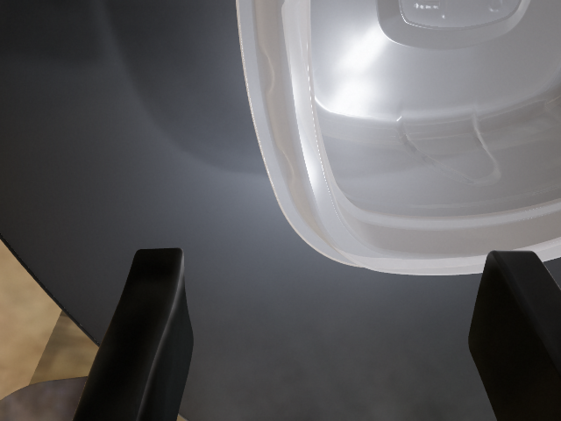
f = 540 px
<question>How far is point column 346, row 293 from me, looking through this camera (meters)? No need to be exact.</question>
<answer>0.23m</answer>
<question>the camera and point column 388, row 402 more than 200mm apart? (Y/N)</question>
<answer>Y</answer>
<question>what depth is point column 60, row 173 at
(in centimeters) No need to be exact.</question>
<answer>16cm</answer>
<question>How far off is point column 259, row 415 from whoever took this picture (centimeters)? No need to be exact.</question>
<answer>24cm</answer>
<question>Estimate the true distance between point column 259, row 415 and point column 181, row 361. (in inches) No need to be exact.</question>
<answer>7in</answer>
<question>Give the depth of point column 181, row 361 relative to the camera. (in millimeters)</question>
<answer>85mm</answer>
